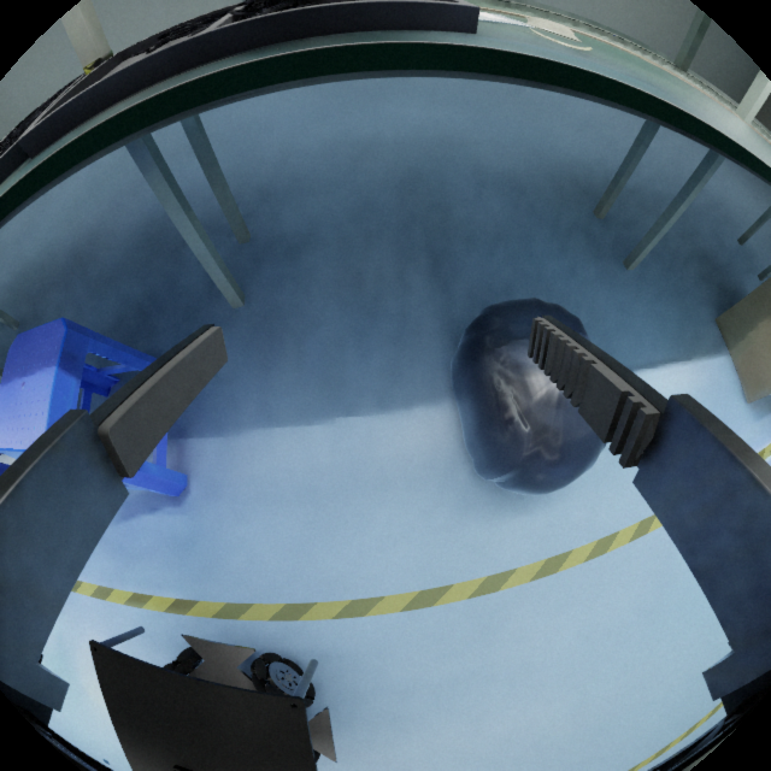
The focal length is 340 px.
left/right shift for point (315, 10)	Left: 5.2 centimeters.
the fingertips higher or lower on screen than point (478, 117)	Lower.
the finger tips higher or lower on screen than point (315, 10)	Lower.
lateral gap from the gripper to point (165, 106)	Left: 17.8 centimeters.
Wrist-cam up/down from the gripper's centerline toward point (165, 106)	Up.
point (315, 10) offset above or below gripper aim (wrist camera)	Up: 23.5 centimeters.
